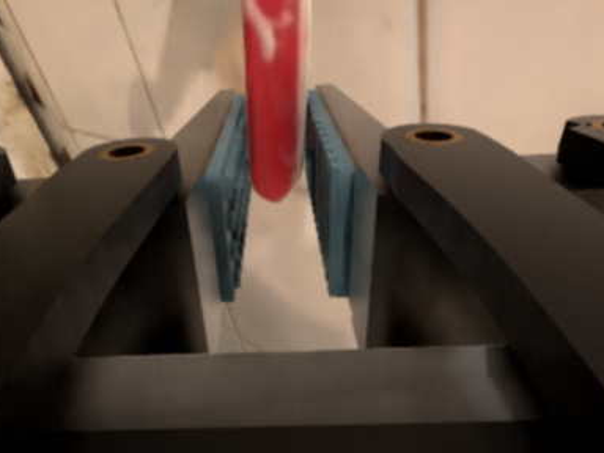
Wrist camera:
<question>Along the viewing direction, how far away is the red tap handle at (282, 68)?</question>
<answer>I'd say 85 millimeters.</answer>
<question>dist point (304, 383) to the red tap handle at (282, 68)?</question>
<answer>Best guess: 74 millimeters.</answer>
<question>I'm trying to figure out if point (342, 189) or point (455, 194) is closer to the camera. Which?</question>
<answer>That's point (455, 194).</answer>
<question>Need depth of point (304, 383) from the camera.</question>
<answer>24 millimeters.</answer>
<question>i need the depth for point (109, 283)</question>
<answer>That's 29 millimeters.</answer>
